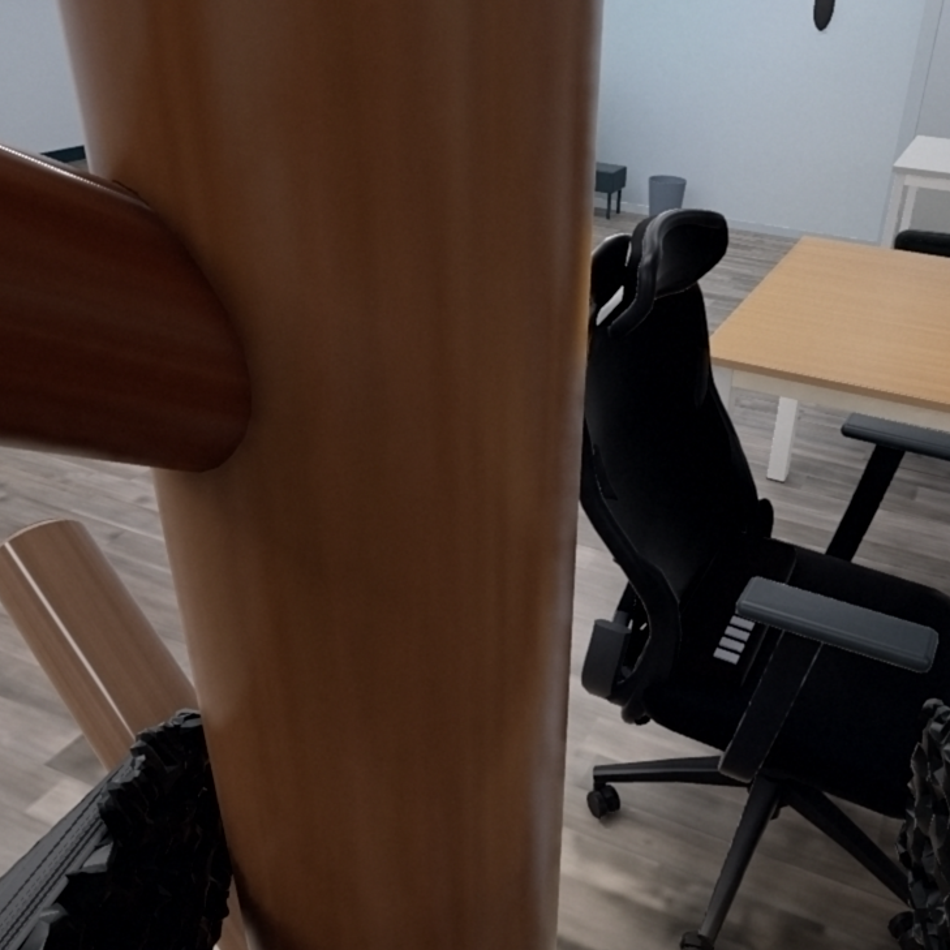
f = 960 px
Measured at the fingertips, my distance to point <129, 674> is 2.9 inches.
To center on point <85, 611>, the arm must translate left.
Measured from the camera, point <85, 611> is 5.6 inches away.
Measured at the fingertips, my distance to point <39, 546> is 3.7 inches.
